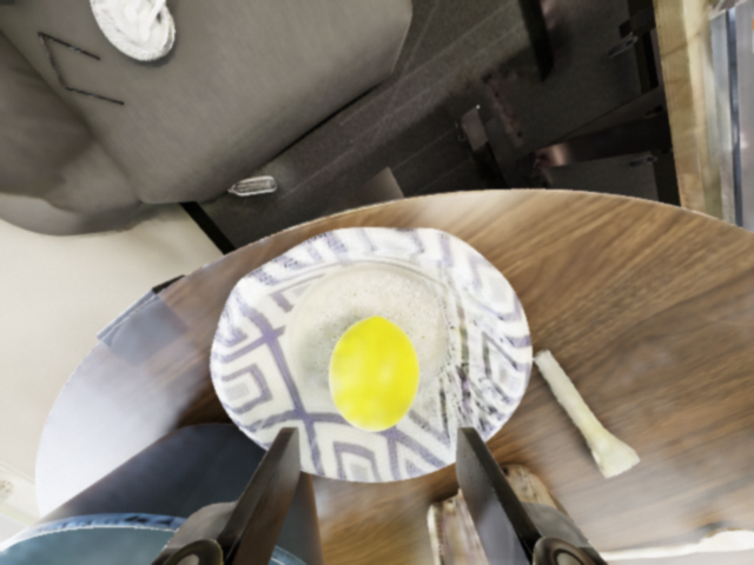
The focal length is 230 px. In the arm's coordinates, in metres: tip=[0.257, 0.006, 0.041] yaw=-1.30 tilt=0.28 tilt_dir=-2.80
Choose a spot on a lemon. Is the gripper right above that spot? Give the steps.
Lemon: at (381, 350)
Spot straight below the gripper: (377, 422)
Offset right in the image ≈ 0.002 m
Offset up in the image ≈ 0.032 m
Image right, in the arm's axes = (cos(yaw), sin(yaw)) = (cos(-1.30), sin(-1.30)) = (0.267, -0.964)
Image up, in the arm's axes = (-sin(yaw), cos(yaw)) = (0.964, 0.267)
Move = offset right * image right + offset up * image up = 0.002 * (0.267, -0.964) + 0.032 * (0.964, 0.267) = (0.031, 0.007) m
Goal = tip + move = (0.257, 0.006) + (0.031, 0.007) = (0.288, 0.013) m
Distance to move = sqrt(0.031^2 + 0.007^2) = 0.032 m
Lined up (within 0.02 m)? 0.032 >= 0.02, so no
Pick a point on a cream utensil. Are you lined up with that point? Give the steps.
Cream utensil: at (603, 446)
Spot straight below the gripper: (377, 422)
Offset right in the image ≈ 0.165 m
Offset up in the image ≈ -0.078 m
Image right, in the arm's axes = (cos(yaw), sin(yaw)) = (cos(-1.30), sin(-1.30)) = (0.267, -0.964)
Image up, in the arm's axes = (-sin(yaw), cos(yaw)) = (0.964, 0.267)
Move = offset right * image right + offset up * image up = 0.165 * (0.267, -0.964) + (-0.078) * (0.964, 0.267) = (-0.031, -0.180) m
Goal = tip + move = (0.257, 0.006) + (-0.031, -0.180) = (0.226, -0.174) m
Distance to move = sqrt((-0.031)^2 + (-0.180)^2) = 0.183 m
Lined up (within 0.02 m)? 0.183 >= 0.02, so no
